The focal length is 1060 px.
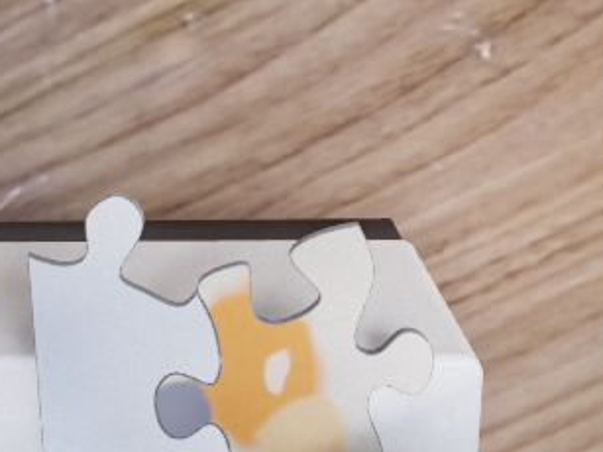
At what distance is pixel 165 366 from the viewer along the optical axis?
15.4 centimetres

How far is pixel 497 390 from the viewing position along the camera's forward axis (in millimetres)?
251

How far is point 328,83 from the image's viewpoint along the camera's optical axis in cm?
22.8

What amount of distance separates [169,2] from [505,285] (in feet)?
0.323

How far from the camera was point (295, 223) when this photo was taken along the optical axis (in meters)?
0.232

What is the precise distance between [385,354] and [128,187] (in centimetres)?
9.5

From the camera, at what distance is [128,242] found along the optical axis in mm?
148

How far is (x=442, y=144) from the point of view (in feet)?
0.766

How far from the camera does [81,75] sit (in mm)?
223

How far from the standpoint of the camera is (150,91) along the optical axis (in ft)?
0.740

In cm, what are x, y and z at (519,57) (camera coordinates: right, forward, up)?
(4.6, 22.9, 3.6)

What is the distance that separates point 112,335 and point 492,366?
0.400ft

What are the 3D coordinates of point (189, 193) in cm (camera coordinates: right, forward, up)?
(-2.5, 23.3, 0.7)

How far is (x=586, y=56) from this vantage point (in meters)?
0.230

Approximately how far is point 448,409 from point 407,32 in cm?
9.5

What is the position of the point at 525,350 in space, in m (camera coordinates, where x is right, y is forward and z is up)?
(0.051, 0.249, -0.029)
